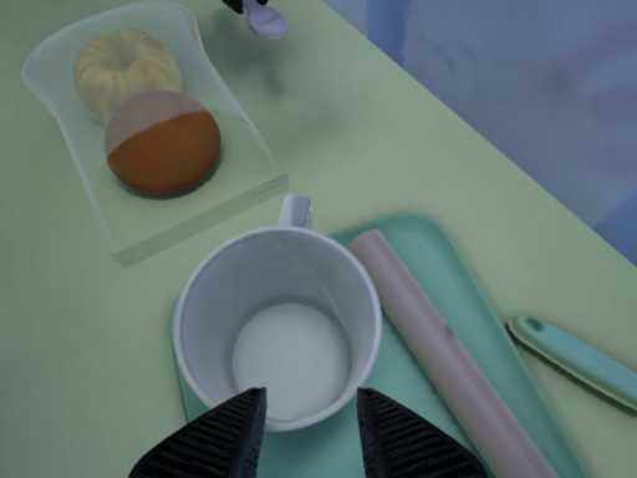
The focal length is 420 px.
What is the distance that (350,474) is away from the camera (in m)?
0.26

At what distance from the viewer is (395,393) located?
0.929ft

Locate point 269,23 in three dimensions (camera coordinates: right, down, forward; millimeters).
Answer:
(-41, -182, 356)

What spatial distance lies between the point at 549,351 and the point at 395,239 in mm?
132

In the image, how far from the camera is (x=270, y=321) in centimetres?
30.2

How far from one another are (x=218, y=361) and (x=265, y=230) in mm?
96

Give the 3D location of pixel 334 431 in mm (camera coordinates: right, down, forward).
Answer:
(10, 125, 273)

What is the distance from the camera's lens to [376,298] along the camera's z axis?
205mm

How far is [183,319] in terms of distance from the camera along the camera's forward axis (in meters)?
0.20

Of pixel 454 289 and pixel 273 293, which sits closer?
pixel 273 293

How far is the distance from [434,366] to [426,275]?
0.08 m

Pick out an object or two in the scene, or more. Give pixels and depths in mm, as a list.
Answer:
- white mug (274, 311): 306 mm
- pink rolling pin (526, 462): 237 mm
- clear plastic bag (90, 95): 320 mm

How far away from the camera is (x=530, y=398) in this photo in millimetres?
277

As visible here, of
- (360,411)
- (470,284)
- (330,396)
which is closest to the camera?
(360,411)

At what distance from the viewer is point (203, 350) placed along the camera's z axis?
232mm

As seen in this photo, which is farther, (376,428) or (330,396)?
(330,396)

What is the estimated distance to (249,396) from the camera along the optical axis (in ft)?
0.47

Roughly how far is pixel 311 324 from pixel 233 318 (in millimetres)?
56
